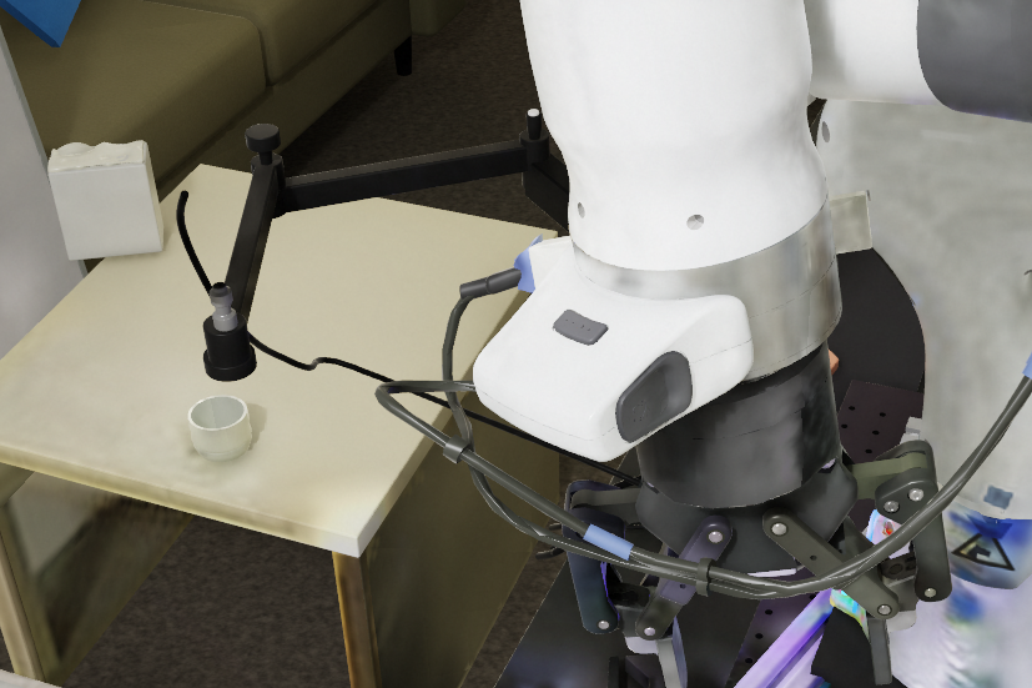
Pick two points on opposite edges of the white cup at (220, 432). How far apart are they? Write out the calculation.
Physical size ≈ 7.5 cm
Edge pixels: (214, 395), (226, 461)
Size in pixels = sqrt((226 - 214)^2 + (461 - 395)^2) = 67 px
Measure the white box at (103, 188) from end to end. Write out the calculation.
Physical size ≈ 13.7 cm
Edge pixels: (95, 146), (116, 255)
Size in pixels = sqrt((116 - 95)^2 + (255 - 146)^2) = 111 px
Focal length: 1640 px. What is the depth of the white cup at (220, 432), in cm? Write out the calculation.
Distance from the camera = focal length * physical size / size in pixels = 1640 * 7.5 / 67 = 183.6 cm
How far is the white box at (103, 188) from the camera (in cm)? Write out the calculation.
Distance from the camera = focal length * physical size / size in pixels = 1640 * 13.7 / 111 = 202.4 cm
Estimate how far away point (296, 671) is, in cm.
214.2
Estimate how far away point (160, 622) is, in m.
2.216
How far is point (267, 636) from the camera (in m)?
2.192
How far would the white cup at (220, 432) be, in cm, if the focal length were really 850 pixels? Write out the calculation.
Distance from the camera = focal length * physical size / size in pixels = 850 * 7.5 / 67 = 95.1 cm
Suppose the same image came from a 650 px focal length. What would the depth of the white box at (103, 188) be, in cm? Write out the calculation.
Distance from the camera = focal length * physical size / size in pixels = 650 * 13.7 / 111 = 80.2 cm
